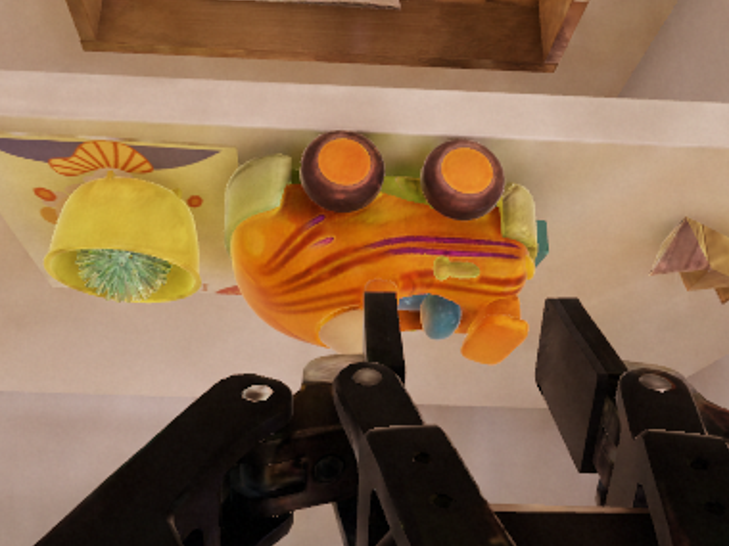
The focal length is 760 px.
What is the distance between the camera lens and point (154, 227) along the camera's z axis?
0.929 feet

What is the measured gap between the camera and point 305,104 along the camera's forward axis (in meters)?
0.275

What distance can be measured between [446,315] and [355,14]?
0.275 meters

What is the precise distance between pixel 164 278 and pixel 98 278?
2.8cm

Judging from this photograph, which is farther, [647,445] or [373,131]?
[373,131]

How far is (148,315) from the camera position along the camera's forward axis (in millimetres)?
446

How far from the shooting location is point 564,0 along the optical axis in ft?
1.480

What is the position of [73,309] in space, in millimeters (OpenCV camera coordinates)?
(-171, 22, 438)

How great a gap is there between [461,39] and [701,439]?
0.419 metres

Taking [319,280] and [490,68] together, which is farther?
[490,68]

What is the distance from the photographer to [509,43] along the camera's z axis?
49.0cm

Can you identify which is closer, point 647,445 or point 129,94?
point 647,445

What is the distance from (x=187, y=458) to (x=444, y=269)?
0.178 meters

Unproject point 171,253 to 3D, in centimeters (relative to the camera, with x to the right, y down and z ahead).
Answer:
(-7.3, -0.7, 28.4)

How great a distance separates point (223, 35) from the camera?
476 millimetres

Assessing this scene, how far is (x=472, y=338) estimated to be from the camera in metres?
0.293

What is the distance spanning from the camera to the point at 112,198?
28.3 cm
